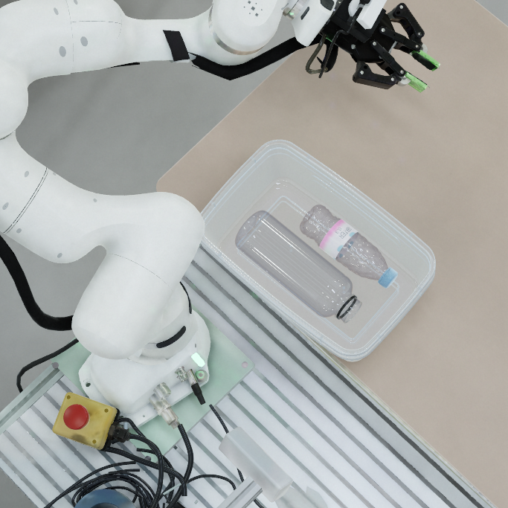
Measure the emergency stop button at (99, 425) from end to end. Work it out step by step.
Physical size ~ 11.9 cm
Opposite edges: (58, 411), (129, 436)
Size in pixels = sqrt((129 - 58)**2 + (436 - 411)**2) = 75 px
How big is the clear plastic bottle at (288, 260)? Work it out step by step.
Physical size ~ 21.9 cm
Opposite edges: (243, 223), (355, 314)
Size in pixels = sqrt((355 - 243)**2 + (314 - 223)**2) = 144 px
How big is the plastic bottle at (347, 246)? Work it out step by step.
Physical size ~ 14.8 cm
Opposite edges: (306, 214), (382, 274)
Size in pixels = sqrt((382 - 306)**2 + (274 - 214)**2) = 97 px
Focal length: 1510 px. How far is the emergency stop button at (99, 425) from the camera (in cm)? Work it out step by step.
Distance from the camera = focal length * physical size / size in pixels = 1510 * 11.9 / 75 = 239.6 cm
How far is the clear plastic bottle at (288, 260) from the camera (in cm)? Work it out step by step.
Distance from the camera = focal length * physical size / size in pixels = 1510 * 21.9 / 144 = 229.6 cm
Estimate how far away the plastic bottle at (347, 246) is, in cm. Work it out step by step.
Distance from the camera = focal length * physical size / size in pixels = 1510 * 14.8 / 97 = 230.4 cm
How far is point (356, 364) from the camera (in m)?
2.32
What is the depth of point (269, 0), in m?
2.13
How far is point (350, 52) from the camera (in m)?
2.21
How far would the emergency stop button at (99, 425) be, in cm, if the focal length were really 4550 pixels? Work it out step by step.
Distance from the camera = focal length * physical size / size in pixels = 4550 * 11.9 / 75 = 721.9 cm
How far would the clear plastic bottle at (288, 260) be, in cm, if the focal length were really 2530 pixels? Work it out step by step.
Distance from the camera = focal length * physical size / size in pixels = 2530 * 21.9 / 144 = 384.8 cm
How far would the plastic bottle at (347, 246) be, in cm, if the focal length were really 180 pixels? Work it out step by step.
Distance from the camera = focal length * physical size / size in pixels = 180 * 14.8 / 97 = 27.5 cm
